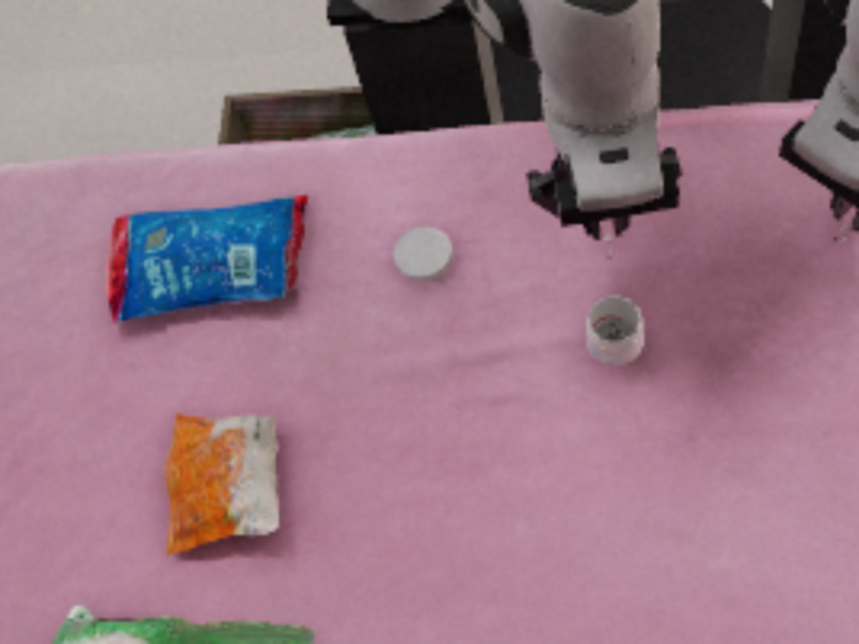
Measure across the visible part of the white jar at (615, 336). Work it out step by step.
True size ≈ 6.1 cm
Opposite edges: (615, 294), (615, 364)
Size in pixels = 364 - 294 = 70 px
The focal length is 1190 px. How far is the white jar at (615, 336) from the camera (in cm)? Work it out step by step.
Depth = focal length × true size / size in pixels = 1190 × 6.1 / 70 = 103.7 cm
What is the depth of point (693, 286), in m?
1.094
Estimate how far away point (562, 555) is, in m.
0.964
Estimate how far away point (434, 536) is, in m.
0.977
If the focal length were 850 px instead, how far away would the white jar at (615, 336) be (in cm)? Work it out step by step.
Depth = focal length × true size / size in pixels = 850 × 6.1 / 70 = 74.1 cm
